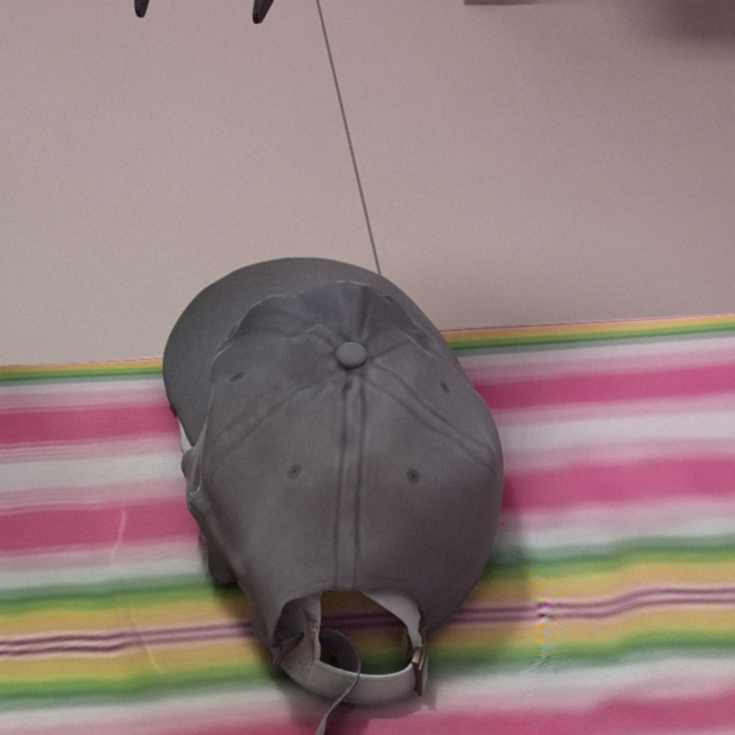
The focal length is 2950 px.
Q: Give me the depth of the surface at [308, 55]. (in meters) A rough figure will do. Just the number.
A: 2.5
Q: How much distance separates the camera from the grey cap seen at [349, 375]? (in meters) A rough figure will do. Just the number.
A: 1.4
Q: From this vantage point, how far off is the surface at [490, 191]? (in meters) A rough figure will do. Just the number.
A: 2.4
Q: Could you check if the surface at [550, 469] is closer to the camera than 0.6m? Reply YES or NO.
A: NO.
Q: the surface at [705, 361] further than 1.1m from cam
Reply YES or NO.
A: YES.
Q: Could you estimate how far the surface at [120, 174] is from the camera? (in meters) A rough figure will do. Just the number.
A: 2.4
